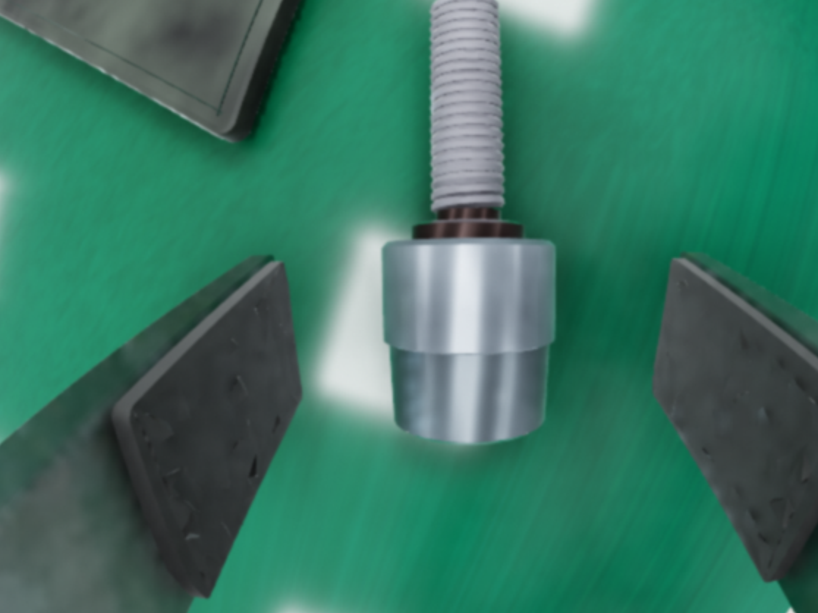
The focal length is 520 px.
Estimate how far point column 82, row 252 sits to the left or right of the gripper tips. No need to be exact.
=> 10 cm left, approximately.
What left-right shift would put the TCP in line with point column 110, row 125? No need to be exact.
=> Probably 9 cm left.
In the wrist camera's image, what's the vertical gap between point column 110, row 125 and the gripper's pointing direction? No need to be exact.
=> You need 4 cm up.
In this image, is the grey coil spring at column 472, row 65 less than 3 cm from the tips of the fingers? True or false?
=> False
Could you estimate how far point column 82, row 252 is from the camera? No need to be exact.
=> It's about 11 cm away.
